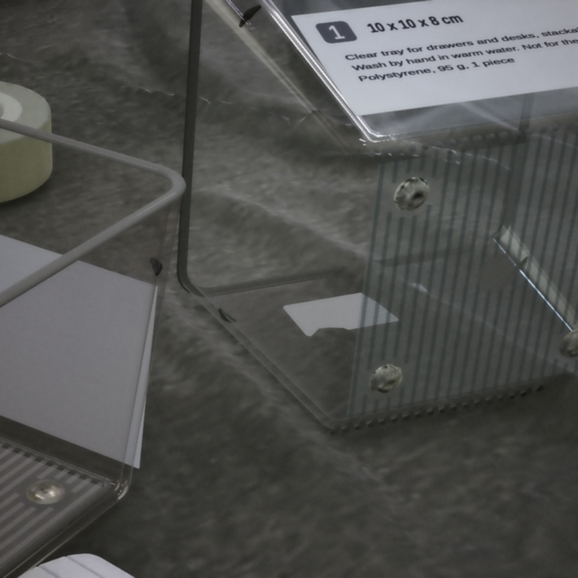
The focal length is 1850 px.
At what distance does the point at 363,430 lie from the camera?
1.456ft

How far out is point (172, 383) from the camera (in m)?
0.455

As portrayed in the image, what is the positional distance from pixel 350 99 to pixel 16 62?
0.262m

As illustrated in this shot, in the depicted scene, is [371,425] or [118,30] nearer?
[371,425]

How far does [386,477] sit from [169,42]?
27.7 cm

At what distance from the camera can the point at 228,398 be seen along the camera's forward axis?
447 mm

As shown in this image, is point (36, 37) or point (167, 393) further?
point (36, 37)

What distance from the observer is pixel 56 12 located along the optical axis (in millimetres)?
690

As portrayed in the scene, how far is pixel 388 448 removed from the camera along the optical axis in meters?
0.437

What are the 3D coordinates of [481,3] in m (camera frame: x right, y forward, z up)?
(0.046, 0.438, 0.068)

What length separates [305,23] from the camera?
1.383 ft

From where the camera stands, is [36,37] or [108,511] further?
[36,37]

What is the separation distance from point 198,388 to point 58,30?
256 millimetres

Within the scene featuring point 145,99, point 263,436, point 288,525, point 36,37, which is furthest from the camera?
point 36,37

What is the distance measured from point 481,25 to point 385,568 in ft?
0.425

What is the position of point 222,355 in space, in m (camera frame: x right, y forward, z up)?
(-0.017, 0.463, -0.017)

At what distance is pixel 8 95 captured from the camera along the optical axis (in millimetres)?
564

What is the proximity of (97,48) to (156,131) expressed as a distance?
0.068 m

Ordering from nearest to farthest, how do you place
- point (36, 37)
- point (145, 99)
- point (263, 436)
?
1. point (263, 436)
2. point (145, 99)
3. point (36, 37)

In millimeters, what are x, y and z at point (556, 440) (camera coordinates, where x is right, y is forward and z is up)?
(64, 441, -36)

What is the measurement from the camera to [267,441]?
1.412 feet

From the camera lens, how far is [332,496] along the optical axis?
0.411m

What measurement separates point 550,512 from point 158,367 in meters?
0.108
